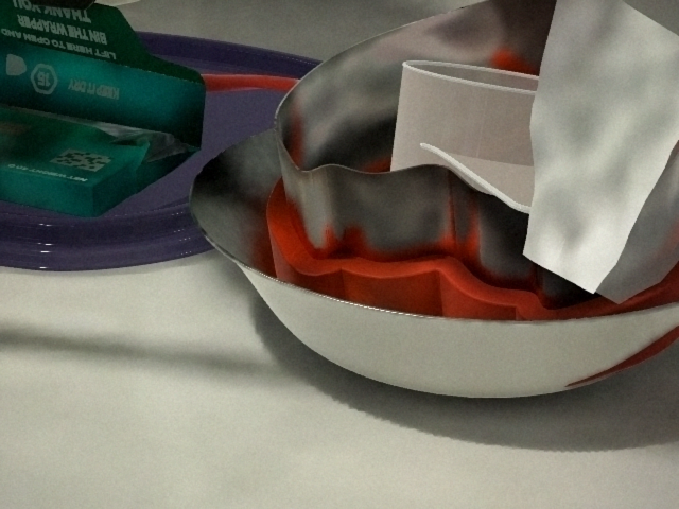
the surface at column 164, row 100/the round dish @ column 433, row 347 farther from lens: surface at column 164, row 100
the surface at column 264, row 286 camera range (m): 0.29
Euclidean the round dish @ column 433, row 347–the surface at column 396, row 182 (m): 0.04
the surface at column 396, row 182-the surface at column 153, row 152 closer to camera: surface at column 396, row 182
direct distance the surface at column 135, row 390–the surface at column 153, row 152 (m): 0.11
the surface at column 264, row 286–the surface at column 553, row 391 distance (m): 0.06
